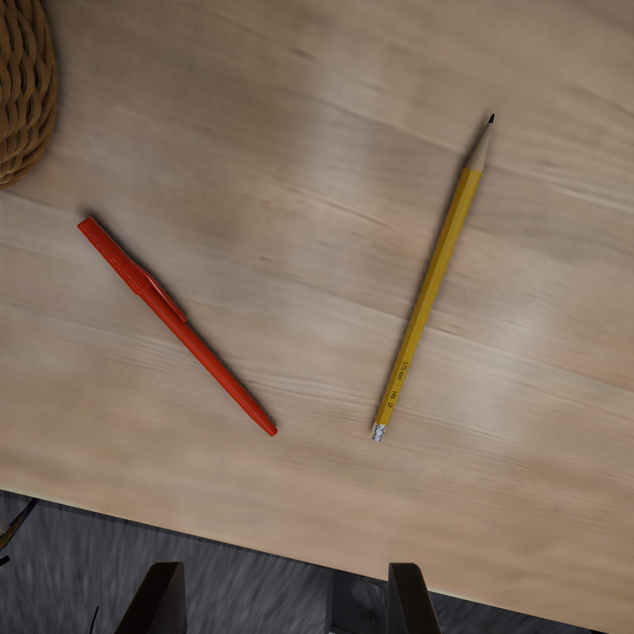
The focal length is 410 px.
straight-line distance pixel (x=366, y=560) to the red pen seen at (x=261, y=418):
17.1cm.
straight-line distance pixel (x=530, y=54) to the yellow pencil seen at (x=420, y=310):
10.7cm.
straight-line distance pixel (x=566, y=419) to pixel (x=461, y=216):
14.5cm.
straight-line distance pixel (x=81, y=59) to pixel (x=423, y=446):
25.5cm.
